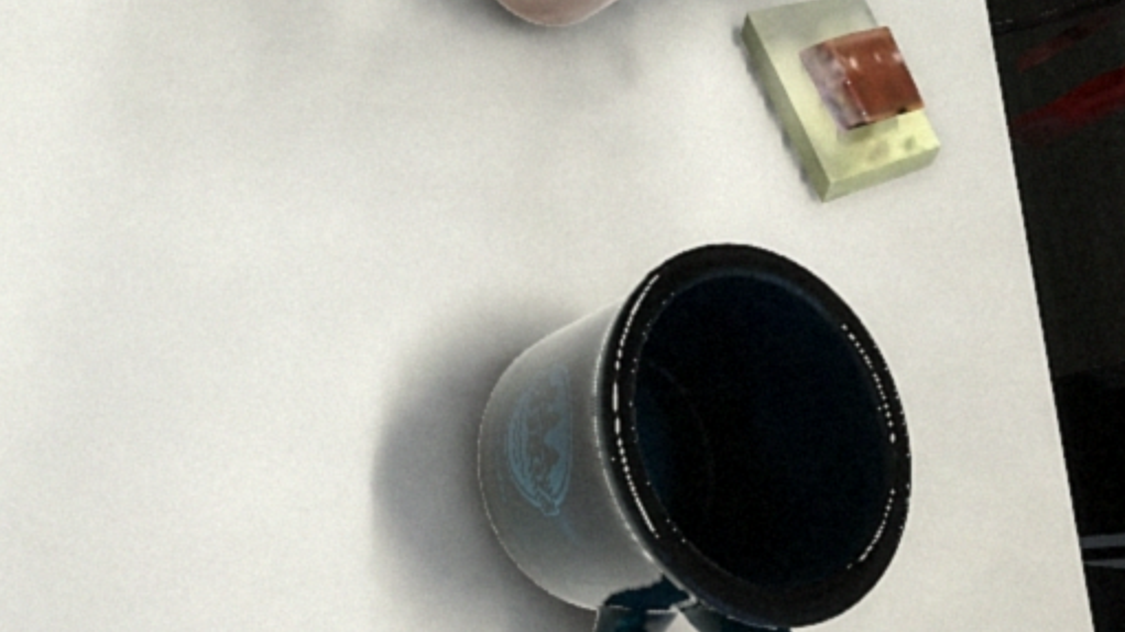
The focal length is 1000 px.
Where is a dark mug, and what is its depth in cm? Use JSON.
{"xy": [736, 371], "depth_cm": 33.7}
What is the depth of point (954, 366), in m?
0.443
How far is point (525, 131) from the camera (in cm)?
38.7
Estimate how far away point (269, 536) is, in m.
0.297
